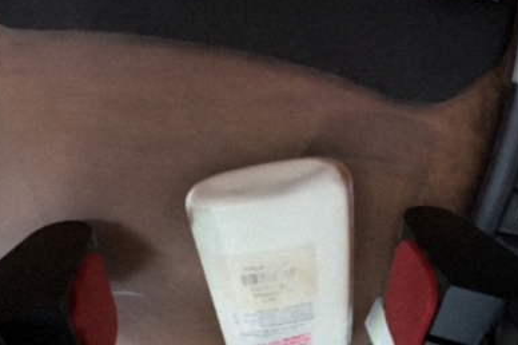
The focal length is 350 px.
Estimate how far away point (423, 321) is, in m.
0.082
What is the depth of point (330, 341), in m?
0.119
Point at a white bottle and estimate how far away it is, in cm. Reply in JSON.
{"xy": [275, 248], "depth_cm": 9.8}
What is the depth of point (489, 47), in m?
0.089
